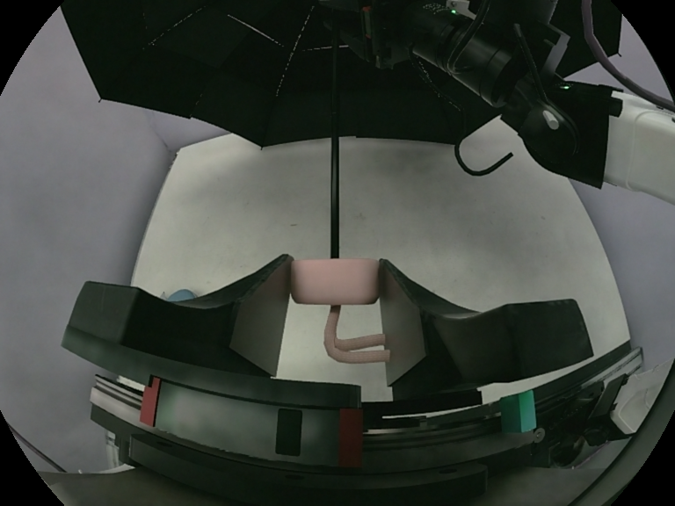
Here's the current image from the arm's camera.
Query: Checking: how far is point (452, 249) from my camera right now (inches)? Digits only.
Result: 16.4
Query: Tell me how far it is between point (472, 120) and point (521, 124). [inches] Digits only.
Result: 16.8
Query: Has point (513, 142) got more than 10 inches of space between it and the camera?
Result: Yes.
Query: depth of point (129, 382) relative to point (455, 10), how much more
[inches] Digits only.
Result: 7.8
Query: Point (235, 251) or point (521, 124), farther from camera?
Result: point (235, 251)
